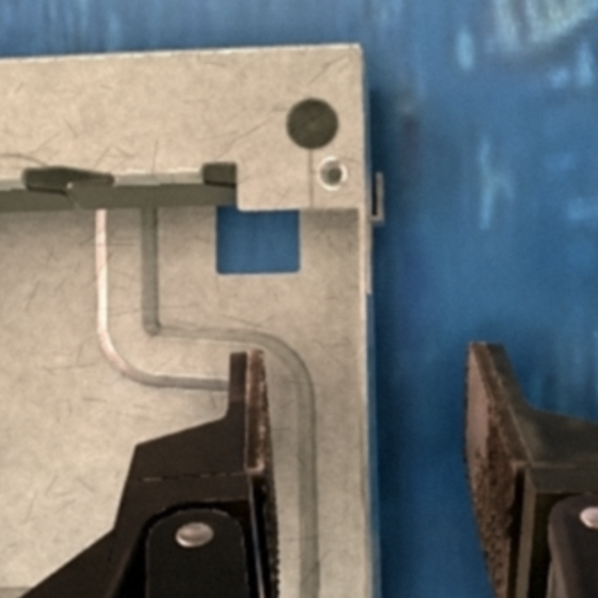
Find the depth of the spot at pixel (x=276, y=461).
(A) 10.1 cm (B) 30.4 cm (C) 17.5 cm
(C) 17.5 cm
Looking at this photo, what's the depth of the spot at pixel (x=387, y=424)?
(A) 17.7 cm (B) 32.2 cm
(A) 17.7 cm
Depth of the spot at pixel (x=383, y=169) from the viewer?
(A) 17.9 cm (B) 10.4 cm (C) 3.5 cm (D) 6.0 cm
(A) 17.9 cm
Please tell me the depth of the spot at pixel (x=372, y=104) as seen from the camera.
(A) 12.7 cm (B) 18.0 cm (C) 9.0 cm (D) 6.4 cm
(B) 18.0 cm
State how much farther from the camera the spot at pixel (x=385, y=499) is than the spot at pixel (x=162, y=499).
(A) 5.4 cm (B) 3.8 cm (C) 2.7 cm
(A) 5.4 cm
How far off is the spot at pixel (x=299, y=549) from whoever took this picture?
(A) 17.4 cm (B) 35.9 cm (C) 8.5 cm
(A) 17.4 cm
